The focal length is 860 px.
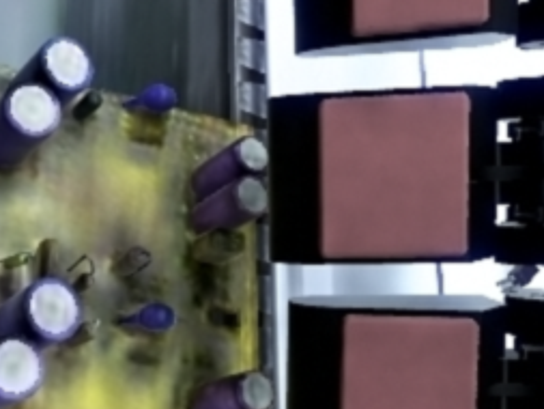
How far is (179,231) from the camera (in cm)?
19.4

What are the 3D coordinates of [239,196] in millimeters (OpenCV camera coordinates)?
(-7, -1, 183)

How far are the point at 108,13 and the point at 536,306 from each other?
0.219 m

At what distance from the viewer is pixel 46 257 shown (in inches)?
6.45

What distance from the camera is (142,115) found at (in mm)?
199

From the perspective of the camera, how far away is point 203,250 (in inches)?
7.45

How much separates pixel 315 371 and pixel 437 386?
17mm

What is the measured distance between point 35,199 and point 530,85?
0.095 meters

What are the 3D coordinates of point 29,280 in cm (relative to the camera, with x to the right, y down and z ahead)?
(-4.9, 1.5, 16.9)

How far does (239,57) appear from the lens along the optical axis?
0.225 m

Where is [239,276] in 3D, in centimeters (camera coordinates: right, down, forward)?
(-0.8, 1.7, 20.0)

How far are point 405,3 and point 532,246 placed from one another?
0.042 meters

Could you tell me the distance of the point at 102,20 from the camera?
0.318m

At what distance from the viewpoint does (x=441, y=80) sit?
258 mm

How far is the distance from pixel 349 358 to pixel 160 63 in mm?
163

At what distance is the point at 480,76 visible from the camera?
268mm

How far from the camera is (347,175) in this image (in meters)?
0.132
